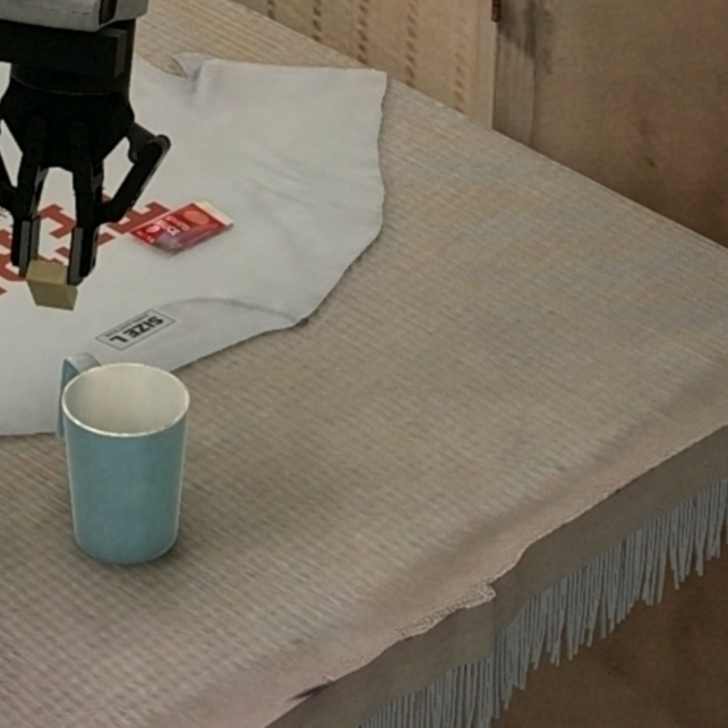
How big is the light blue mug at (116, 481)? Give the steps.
True size ~ 12.4 cm
Edges: (109, 561), (127, 362)
Size in pixels = sqrt((127 - 109)**2 + (561 - 362)**2) = 200 px
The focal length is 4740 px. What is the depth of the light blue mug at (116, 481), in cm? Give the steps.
Distance from the camera = focal length * true size / size in pixels = 4740 * 12.4 / 200 = 293.9 cm
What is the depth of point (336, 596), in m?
2.93
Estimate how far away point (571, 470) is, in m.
3.05
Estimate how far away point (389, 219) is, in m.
3.30
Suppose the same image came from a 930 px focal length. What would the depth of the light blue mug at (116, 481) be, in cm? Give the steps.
Distance from the camera = focal length * true size / size in pixels = 930 * 12.4 / 200 = 57.7 cm
